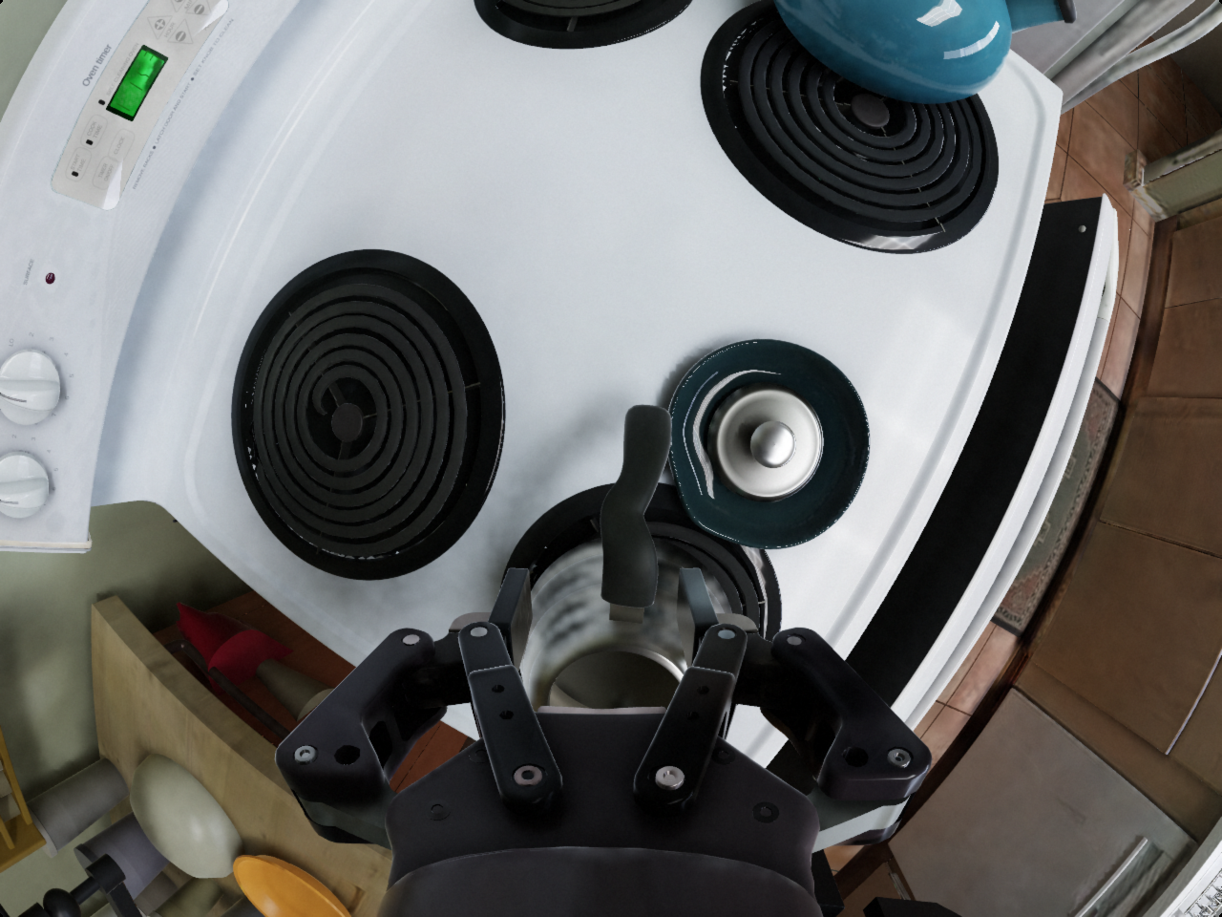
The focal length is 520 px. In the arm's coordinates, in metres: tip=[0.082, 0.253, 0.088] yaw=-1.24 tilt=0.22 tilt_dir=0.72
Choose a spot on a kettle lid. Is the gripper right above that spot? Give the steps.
Kettle lid: pixel (765, 439)
Going straight down, the gripper lands at: (612, 565)
Offset right in the image ≈ 0.082 m
Offset up in the image ≈ 0.049 m
Image right, in the arm's axes = (cos(yaw), sin(yaw)) = (cos(-1.24), sin(-1.24)) = (0.325, -0.946)
Image up, in the arm's axes = (-sin(yaw), cos(yaw)) = (0.946, 0.325)
Move = offset right × image right + offset up × image up = 0.082 × (0.325, -0.946) + 0.049 × (0.946, 0.325) = (0.073, -0.062) m
Goal = tip + move = (0.082, 0.253) + (0.073, -0.062) = (0.155, 0.191) m
Length of the move = √(0.073² + (-0.062)²) = 0.096 m
Lined up (within 0.02 m)? 0.096 ≥ 0.02, so no
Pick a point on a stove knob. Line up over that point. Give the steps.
Stove knob: pixel (23, 377)
Going straight down, the gripper lands at: (612, 565)
Offset right in the image ≈ -0.359 m
Offset up in the image ≈ 0.098 m
Image right, in the arm's axes = (cos(yaw), sin(yaw)) = (cos(-1.24), sin(-1.24)) = (0.325, -0.946)
Image up, in the arm's axes = (-sin(yaw), cos(yaw)) = (0.946, 0.325)
Move = offset right × image right + offset up × image up = -0.359 × (0.325, -0.946) + 0.098 × (0.946, 0.325) = (-0.024, 0.371) m
Goal = tip + move = (0.082, 0.253) + (-0.024, 0.371) = (0.058, 0.624) m
Length of the move = √((-0.024)² + 0.371²) = 0.372 m
Lined up to begin with (within 0.02 m)? 0.372 ≥ 0.02, so no
